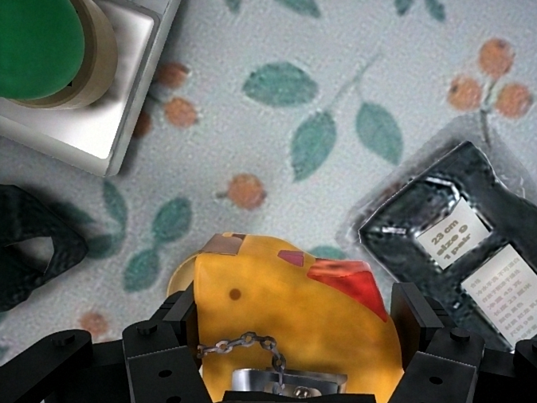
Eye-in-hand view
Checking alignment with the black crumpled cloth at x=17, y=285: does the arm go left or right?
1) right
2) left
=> 2) left
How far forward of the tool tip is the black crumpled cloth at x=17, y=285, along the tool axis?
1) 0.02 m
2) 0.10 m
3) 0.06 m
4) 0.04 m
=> 2) 0.10 m
